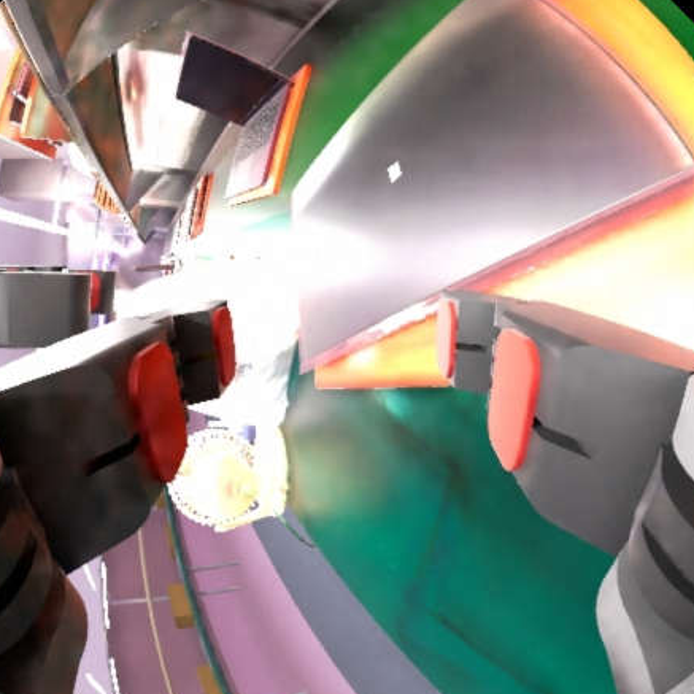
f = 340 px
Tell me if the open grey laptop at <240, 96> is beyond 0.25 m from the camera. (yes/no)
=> Yes.
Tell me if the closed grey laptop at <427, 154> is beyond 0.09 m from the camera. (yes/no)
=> Yes.
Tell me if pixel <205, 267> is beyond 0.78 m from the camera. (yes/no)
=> No.
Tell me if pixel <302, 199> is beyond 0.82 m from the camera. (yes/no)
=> No.
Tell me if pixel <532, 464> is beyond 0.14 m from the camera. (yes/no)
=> No.
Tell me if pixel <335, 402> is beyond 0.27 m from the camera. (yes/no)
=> Yes.
